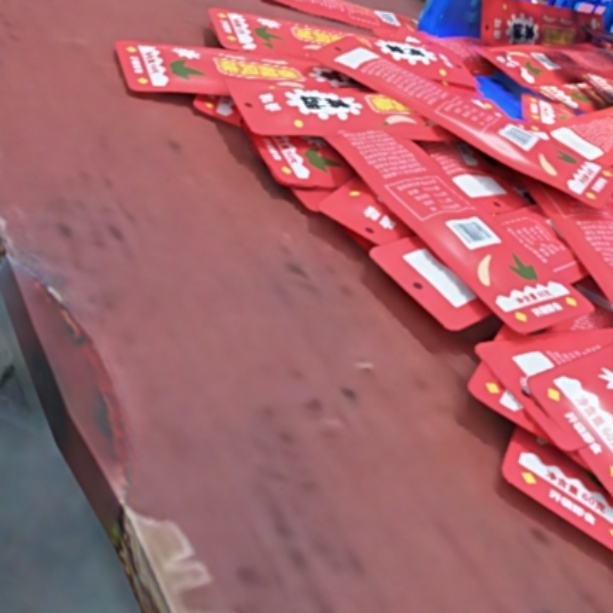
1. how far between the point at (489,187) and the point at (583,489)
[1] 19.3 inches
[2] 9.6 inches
[2] 9.6 inches
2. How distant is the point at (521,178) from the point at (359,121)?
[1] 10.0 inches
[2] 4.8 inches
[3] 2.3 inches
[2] 4.8 inches
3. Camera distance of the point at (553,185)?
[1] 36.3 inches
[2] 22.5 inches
[2] 22.5 inches
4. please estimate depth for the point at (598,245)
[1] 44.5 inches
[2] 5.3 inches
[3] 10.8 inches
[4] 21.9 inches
[4] 21.9 inches
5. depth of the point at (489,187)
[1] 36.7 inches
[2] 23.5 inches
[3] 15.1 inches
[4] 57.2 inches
[2] 23.5 inches
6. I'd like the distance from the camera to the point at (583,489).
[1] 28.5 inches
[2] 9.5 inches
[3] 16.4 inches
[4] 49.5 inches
[3] 16.4 inches
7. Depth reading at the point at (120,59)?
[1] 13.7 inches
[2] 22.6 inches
[2] 22.6 inches
